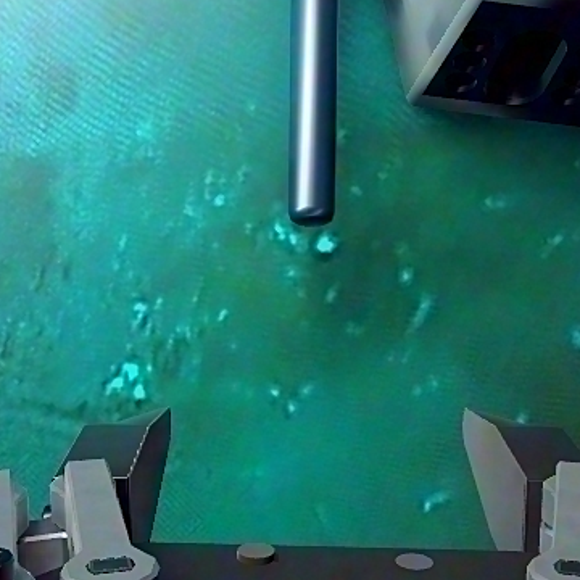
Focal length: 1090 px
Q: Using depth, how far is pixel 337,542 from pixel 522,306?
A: Best guess: 9.8 centimetres.
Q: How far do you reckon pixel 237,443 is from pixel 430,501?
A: They're about 6.6 centimetres apart.
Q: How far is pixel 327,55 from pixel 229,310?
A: It comes to 8.9 centimetres.
